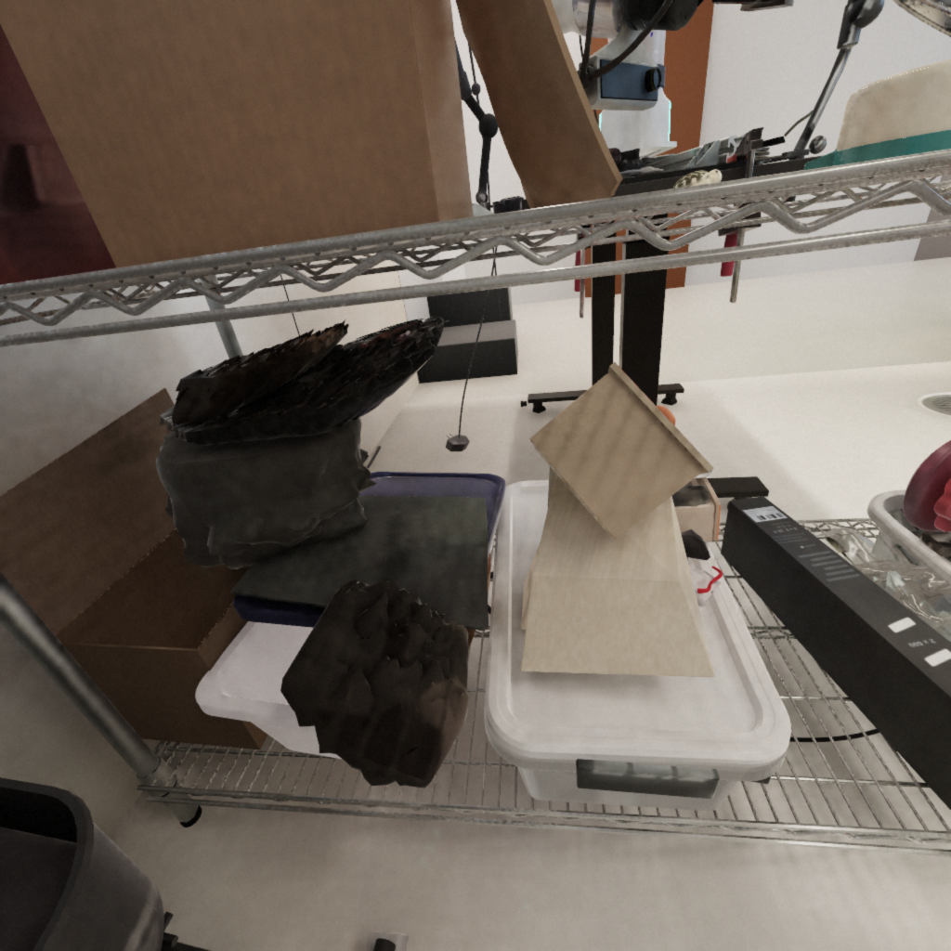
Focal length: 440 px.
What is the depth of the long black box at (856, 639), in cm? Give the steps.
Real size: about 13.3 cm
Edges: (823, 670), (899, 601)
Apparent size = sqrt((899 - 823)^2 + (670 - 601)^2) = 103 px
Distance = focal length * real size / apparent size = 440 * 13.3 / 103 = 56.8 cm
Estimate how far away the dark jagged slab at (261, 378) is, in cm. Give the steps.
Real size: about 5.5 cm
Edges: (252, 352), (267, 393)
Apparent size = sqrt((267 - 252)^2 + (393 - 352)^2) = 44 px
Distance = focal length * real size / apparent size = 440 * 5.5 / 44 = 55.0 cm
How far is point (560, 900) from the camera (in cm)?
52.8
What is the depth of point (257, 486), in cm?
50.6
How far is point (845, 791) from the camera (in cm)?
58.8
